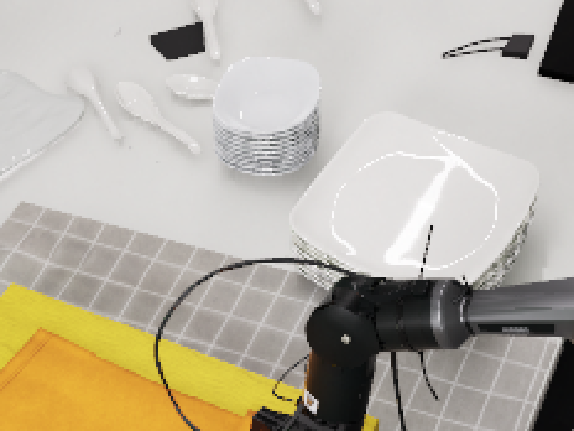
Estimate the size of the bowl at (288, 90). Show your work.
Physical size ≈ 12.4 cm
Opposite edges: (215, 95), (318, 95)
Apparent size = 318 - 215 = 103 px
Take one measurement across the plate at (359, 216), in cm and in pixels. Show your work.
Physical size ≈ 23.5 cm
Opposite edges: (321, 171), (510, 240)
Apparent size = sqrt((510 - 321)^2 + (240 - 171)^2) = 201 px
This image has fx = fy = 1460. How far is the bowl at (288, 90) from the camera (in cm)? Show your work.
Distance from the camera = focal length * physical size / apparent size = 1460 * 12.4 / 103 = 175.8 cm
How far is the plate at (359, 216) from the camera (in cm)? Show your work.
Distance from the camera = focal length * physical size / apparent size = 1460 * 23.5 / 201 = 170.7 cm
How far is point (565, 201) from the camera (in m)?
1.741
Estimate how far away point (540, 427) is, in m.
2.470
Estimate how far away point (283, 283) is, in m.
1.671
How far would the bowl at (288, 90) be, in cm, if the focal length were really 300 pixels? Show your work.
Distance from the camera = focal length * physical size / apparent size = 300 * 12.4 / 103 = 36.1 cm
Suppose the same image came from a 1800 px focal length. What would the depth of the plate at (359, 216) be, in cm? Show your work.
Distance from the camera = focal length * physical size / apparent size = 1800 * 23.5 / 201 = 210.4 cm
